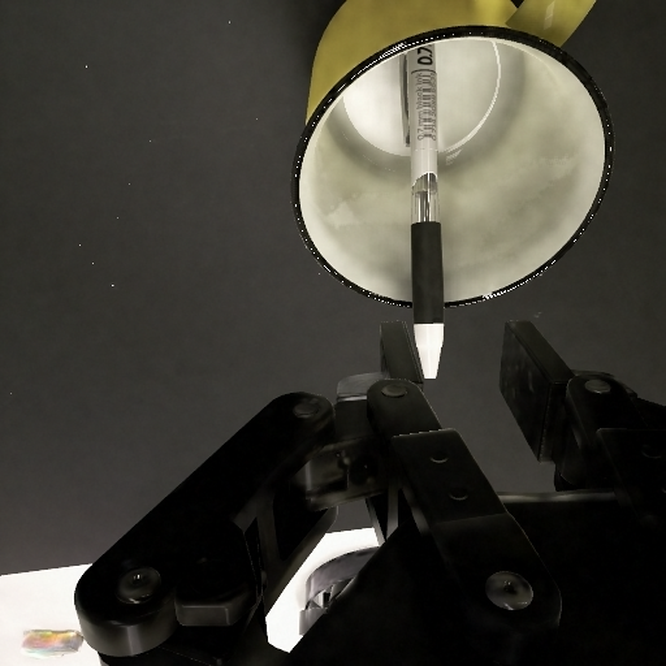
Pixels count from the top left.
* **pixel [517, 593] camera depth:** 6.8 centimetres.
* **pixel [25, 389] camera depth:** 38.1 centimetres.
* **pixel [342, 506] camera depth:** 48.9 centimetres.
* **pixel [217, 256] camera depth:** 30.9 centimetres.
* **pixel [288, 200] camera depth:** 28.6 centimetres.
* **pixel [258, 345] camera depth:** 35.5 centimetres.
